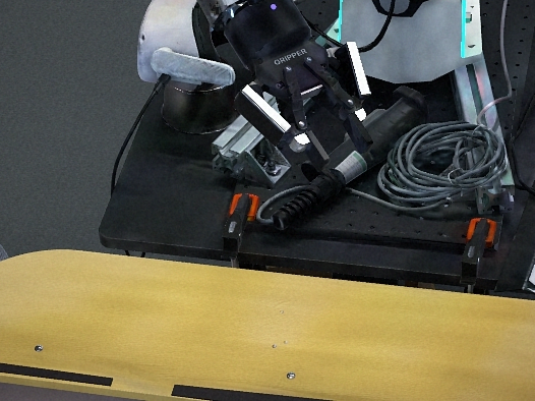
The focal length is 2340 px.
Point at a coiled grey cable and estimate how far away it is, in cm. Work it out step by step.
Location: (484, 136)
Opposite edges: (385, 162), (507, 162)
Size in the image = 507 − 385 = 122 px
Actual size ≈ 13.9 cm
Distance = focal length × actual size ÷ size in the image = 2340 × 13.9 ÷ 122 = 266.6 cm
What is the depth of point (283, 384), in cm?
201.4
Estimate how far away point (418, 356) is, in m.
2.034
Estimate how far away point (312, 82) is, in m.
2.246
